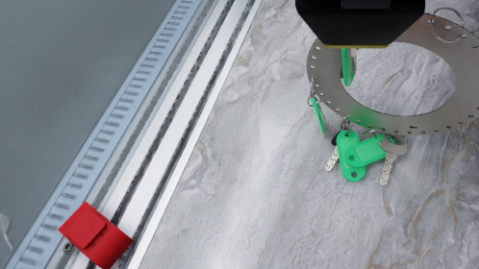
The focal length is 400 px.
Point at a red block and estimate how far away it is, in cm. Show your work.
Pixel: (86, 223)
Endpoints: (71, 215), (120, 257)
Apparent span = √((120 - 71)² + (257 - 215)²) = 65 px
Actual span ≈ 6.0 cm
Distance from the camera = focal length × actual span / apparent span = 400 × 6.0 / 65 = 36.9 cm
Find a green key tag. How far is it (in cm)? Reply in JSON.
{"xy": [345, 52], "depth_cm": 26.5}
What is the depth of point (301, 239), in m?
0.341
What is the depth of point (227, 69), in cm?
47.8
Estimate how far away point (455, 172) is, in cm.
35.3
